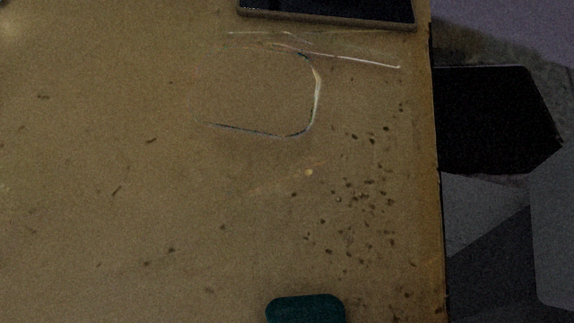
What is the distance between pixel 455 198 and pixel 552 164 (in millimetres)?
383

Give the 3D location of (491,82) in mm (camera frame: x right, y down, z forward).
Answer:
(643, -249, 1208)

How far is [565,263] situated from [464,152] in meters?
0.84

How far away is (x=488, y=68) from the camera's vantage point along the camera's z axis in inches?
46.19

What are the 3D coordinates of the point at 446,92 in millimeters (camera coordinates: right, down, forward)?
(507, -219, 1228)

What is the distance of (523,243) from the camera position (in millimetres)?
494

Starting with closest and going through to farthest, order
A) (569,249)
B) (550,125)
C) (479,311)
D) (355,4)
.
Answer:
1. (355,4)
2. (569,249)
3. (479,311)
4. (550,125)

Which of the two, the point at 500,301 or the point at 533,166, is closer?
the point at 500,301

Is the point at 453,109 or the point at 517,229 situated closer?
the point at 517,229

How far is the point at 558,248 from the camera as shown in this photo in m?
0.40

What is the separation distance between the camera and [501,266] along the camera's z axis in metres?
0.53

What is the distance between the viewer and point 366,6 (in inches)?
13.50

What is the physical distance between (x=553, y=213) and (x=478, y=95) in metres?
0.93

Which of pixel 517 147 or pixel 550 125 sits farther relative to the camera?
pixel 517 147

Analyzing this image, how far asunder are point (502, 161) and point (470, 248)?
62.8 centimetres

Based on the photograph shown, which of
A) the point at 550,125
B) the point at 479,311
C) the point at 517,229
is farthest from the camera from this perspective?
the point at 550,125

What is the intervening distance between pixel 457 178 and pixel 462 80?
492 mm

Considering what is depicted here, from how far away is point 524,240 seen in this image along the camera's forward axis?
0.49 metres

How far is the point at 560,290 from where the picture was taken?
38.2 centimetres

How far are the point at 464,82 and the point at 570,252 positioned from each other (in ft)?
3.05

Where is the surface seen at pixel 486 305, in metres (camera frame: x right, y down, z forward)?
(0.290, 0.209, 0.560)

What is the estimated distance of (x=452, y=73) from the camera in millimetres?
1173

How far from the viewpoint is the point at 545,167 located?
1.484 feet
